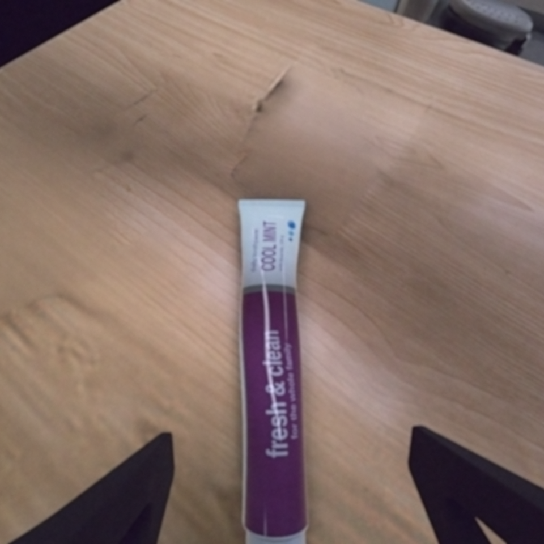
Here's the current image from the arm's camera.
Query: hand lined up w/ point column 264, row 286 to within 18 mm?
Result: no
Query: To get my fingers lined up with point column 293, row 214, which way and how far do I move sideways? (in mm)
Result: right: 12 mm
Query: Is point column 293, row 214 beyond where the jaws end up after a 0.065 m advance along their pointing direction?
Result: yes
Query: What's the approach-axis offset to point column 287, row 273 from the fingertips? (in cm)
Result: ~8.9 cm
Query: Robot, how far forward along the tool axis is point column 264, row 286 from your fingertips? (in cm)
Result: ~8.1 cm
